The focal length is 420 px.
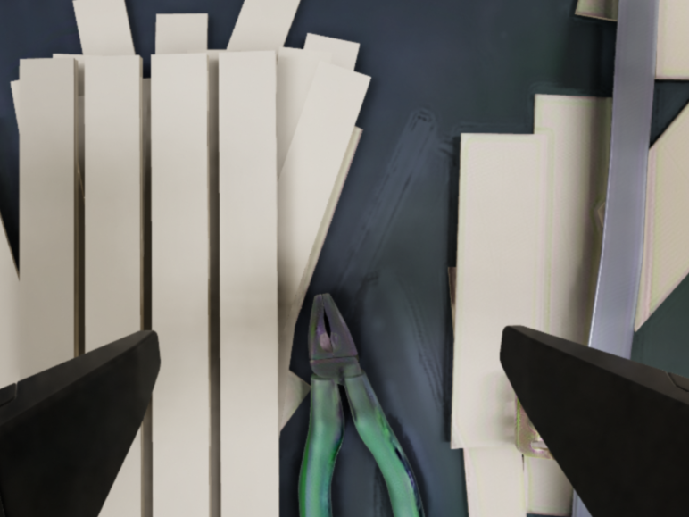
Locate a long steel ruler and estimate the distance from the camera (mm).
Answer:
(624, 292), 205 mm

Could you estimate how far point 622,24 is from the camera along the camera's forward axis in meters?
0.204

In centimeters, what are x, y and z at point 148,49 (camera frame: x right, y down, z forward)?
(-10.2, -10.8, 20.6)

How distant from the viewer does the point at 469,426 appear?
0.208 metres

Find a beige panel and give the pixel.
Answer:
[485, 492]

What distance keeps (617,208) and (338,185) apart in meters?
0.129

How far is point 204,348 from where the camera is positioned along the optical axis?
189mm

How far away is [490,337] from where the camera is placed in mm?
209

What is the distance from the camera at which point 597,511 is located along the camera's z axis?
8.3cm

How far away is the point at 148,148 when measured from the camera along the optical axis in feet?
0.657

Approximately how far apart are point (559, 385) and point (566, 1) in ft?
0.676

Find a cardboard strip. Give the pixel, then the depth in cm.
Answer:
[251, 287], 18.9 cm

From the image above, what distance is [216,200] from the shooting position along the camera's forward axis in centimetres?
20.0

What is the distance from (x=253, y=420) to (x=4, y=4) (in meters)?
0.250

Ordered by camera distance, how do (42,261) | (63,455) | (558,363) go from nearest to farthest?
(63,455), (558,363), (42,261)

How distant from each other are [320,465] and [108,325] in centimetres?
11.8

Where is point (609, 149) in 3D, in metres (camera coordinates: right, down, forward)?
(0.126, -0.053, 0.214)

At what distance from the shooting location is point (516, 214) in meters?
0.209

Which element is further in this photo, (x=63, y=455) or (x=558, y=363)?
(x=558, y=363)
